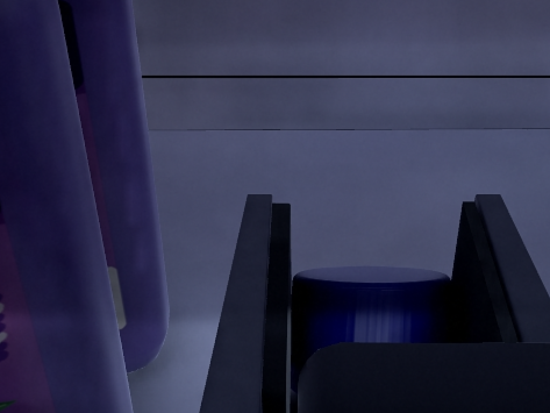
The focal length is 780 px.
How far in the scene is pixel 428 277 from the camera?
127 mm

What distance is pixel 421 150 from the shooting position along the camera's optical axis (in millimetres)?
505

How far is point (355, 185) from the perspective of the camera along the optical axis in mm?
472

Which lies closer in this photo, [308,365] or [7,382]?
[308,365]

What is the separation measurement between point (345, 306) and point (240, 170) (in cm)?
37.2

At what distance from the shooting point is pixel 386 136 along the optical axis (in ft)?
1.708

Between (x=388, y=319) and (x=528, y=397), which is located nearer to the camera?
(x=528, y=397)

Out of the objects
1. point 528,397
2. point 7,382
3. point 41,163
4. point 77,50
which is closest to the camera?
point 528,397

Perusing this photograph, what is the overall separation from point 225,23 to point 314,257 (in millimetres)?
167

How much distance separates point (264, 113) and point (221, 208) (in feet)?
0.318

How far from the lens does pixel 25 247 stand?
0.210 m

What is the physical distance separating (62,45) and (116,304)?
5.45 inches

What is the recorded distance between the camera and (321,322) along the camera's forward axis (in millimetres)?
123

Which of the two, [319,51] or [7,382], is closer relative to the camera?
[7,382]

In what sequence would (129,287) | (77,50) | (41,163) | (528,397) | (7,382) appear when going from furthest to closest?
1. (129,287)
2. (77,50)
3. (7,382)
4. (41,163)
5. (528,397)

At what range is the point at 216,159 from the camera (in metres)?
0.500

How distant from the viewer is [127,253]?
12.04 inches

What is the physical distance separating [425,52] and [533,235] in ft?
0.464

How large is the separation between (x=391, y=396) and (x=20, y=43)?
0.534 ft

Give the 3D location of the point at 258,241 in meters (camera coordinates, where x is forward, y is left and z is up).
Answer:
(0.119, 0.002, -0.005)

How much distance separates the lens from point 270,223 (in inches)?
4.83

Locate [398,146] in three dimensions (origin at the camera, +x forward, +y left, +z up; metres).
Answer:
(0.510, -0.081, 0.040)

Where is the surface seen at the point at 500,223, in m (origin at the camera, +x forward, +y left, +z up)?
(0.121, -0.035, -0.003)
